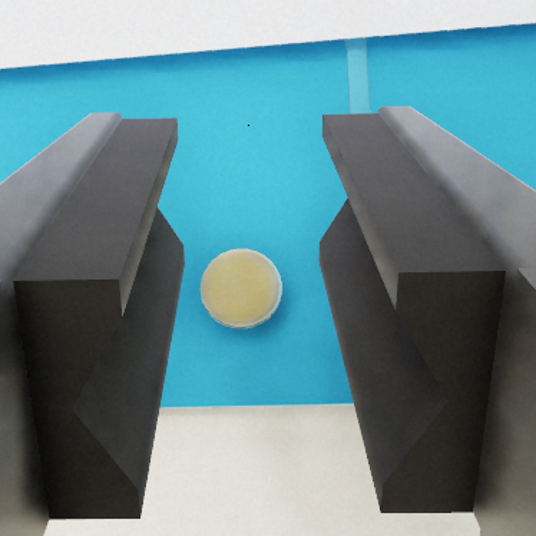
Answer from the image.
**What's the minimum gripper opening that fits around the small round disc at pixel column 228, row 298? I need it in cm.**
1.4 cm, roughly.

**In this picture, how far from the camera is the small round disc at pixel column 228, row 298? I need it in cm.**
Looks like 13.2 cm.

